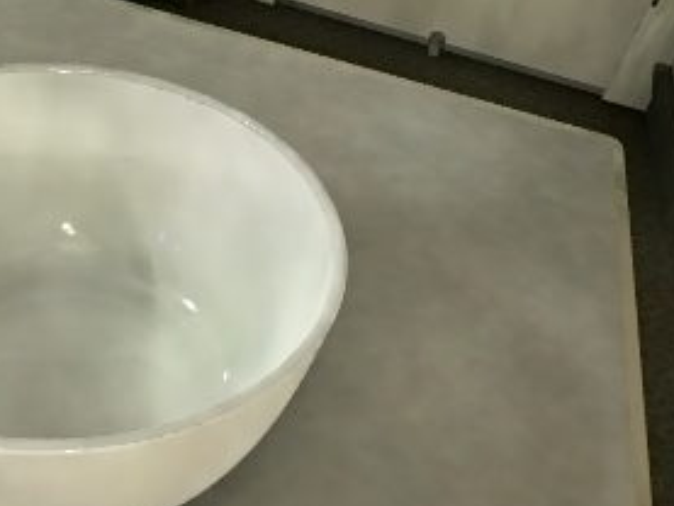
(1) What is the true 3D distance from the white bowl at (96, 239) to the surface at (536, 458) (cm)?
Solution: 18.0 centimeters
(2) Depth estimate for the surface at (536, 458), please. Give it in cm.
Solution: 30.1 centimeters
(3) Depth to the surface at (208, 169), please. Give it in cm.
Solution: 28.9 centimeters
